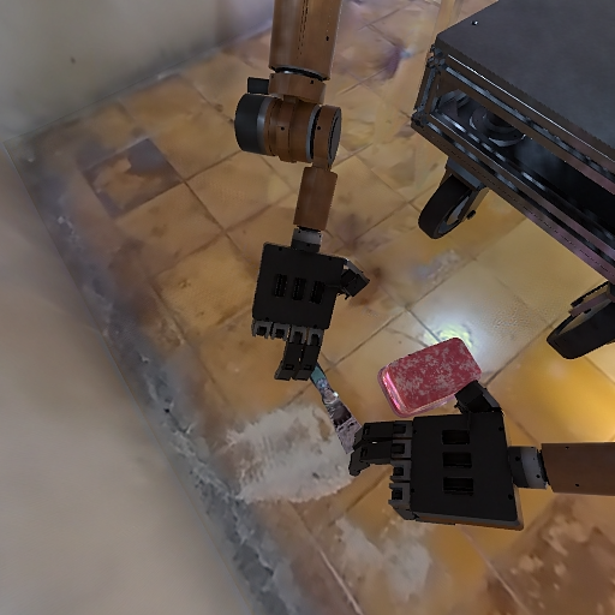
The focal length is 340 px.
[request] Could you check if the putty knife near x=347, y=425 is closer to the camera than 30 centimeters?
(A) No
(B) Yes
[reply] A
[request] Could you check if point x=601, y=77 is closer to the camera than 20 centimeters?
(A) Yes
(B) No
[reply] B
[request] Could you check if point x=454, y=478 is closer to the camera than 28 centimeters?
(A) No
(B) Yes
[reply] A
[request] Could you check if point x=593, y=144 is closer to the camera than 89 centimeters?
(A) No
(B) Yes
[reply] B
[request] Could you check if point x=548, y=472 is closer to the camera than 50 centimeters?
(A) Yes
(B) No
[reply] A
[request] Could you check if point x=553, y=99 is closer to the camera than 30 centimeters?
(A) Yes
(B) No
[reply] B
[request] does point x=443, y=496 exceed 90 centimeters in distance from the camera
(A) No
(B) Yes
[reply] A
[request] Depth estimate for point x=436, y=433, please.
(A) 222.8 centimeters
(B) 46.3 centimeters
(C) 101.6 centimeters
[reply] B
